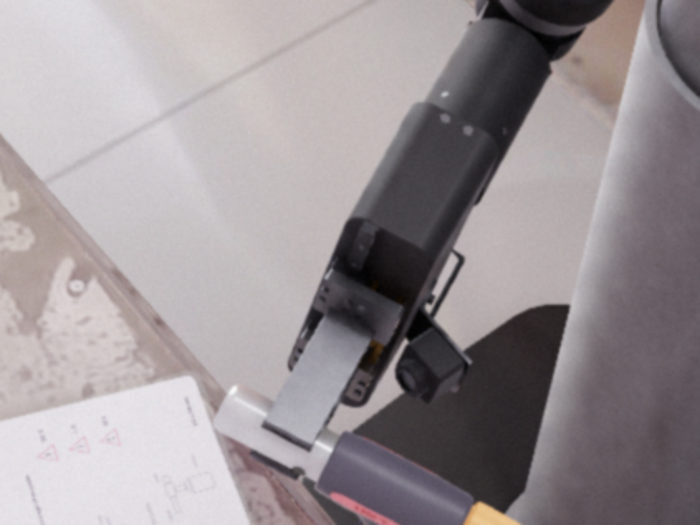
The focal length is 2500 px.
If you stretched a string from pixel (689, 204) straight to pixel (538, 371), how long would it be in m? Just the number.
0.76
How much distance separates the camera from pixel (570, 411) in m? Just the number.
1.87
Pixel (661, 500) and pixel (159, 461): which one is nearer to the camera?
pixel (159, 461)
Compute the depth of pixel (434, 428) in camera coordinates. Use m. Just the number.
2.27
